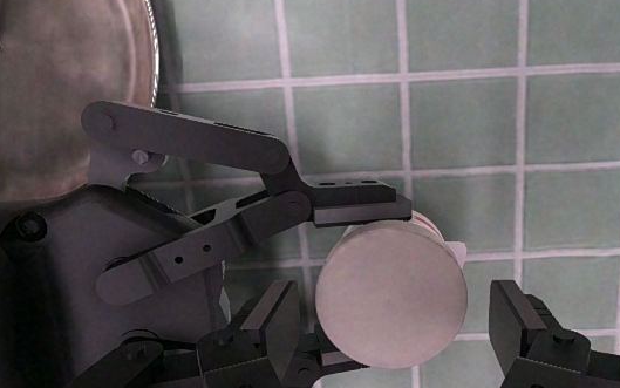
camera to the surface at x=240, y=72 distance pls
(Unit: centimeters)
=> about 19.9 centimetres
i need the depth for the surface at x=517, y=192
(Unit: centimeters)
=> about 18.4 centimetres
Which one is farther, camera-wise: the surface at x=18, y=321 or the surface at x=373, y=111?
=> the surface at x=373, y=111
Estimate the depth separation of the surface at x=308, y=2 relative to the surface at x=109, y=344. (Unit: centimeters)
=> about 2.6 centimetres
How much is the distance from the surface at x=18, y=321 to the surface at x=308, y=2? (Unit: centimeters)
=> about 14.4 centimetres
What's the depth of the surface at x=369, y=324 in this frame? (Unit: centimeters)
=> about 15.7 centimetres
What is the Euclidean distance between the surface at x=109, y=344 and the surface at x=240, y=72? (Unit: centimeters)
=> about 11.1 centimetres
